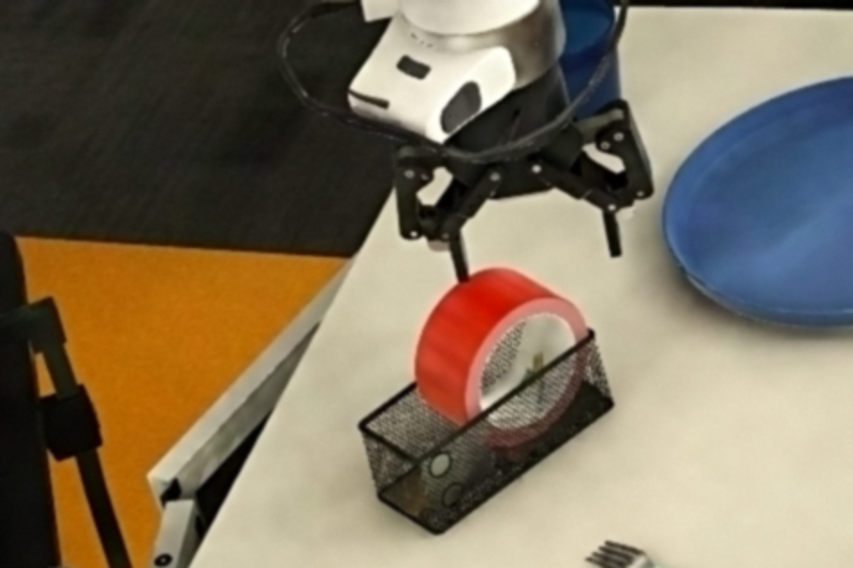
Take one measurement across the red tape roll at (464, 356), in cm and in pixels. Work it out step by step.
Real span ~ 10.0 cm
Edges: (416, 386), (549, 290)
Span in pixels = sqrt((549 - 416)**2 + (386 - 290)**2) = 164 px
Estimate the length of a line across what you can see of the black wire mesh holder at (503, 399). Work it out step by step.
Real span ~ 16.7 cm
Edges: (377, 495), (595, 334)
Span in pixels = sqrt((595 - 377)**2 + (495 - 334)**2) = 271 px
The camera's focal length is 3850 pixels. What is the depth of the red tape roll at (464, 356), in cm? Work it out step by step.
Distance from the camera = focal length * real span / span in pixels = 3850 * 10.0 / 164 = 234.8 cm
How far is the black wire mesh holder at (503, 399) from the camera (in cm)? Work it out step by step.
Distance from the camera = focal length * real span / span in pixels = 3850 * 16.7 / 271 = 237.3 cm
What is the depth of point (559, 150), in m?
2.250
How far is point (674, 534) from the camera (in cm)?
229.5
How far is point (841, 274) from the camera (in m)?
2.429
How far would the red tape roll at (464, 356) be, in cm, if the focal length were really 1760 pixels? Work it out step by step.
Distance from the camera = focal length * real span / span in pixels = 1760 * 10.0 / 164 = 107.3 cm
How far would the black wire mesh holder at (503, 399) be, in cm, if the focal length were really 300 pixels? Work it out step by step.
Distance from the camera = focal length * real span / span in pixels = 300 * 16.7 / 271 = 18.5 cm
